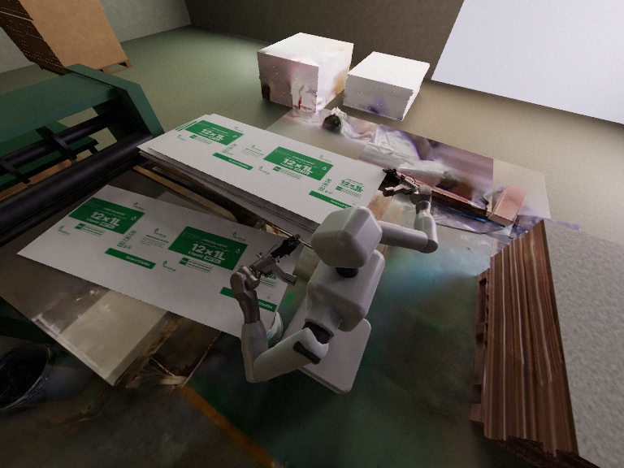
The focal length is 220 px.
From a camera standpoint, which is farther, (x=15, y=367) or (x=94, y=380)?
(x=94, y=380)

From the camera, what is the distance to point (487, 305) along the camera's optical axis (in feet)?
5.813

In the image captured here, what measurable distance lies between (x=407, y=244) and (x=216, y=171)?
106.9 cm

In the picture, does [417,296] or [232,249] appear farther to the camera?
[417,296]

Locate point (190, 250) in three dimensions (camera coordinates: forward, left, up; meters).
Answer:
(1.193, 0.663, -0.091)

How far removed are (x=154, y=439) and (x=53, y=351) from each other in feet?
2.608

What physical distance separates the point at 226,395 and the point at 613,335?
2.235 m

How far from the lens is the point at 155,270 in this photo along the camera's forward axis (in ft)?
3.667

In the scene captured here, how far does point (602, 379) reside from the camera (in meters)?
1.015

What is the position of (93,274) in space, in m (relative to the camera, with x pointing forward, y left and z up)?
(1.090, 1.088, -0.201)

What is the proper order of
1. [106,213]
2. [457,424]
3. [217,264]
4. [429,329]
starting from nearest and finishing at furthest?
[217,264] < [106,213] < [457,424] < [429,329]

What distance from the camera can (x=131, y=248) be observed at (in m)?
1.185

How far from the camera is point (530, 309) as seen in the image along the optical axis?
1372 mm

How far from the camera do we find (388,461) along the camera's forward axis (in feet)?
4.319

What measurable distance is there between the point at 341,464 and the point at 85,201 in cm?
223.8

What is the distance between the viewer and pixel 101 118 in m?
1.582

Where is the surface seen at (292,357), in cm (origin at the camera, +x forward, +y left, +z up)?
(60.8, 5.5, -34.4)

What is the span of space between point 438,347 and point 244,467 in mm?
1516

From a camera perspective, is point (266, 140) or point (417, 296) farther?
point (417, 296)

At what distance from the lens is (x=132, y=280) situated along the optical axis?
1.080 meters

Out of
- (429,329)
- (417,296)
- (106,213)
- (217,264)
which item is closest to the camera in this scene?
(217,264)

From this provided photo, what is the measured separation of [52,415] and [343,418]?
183.0cm

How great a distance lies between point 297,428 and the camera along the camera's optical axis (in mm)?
1385
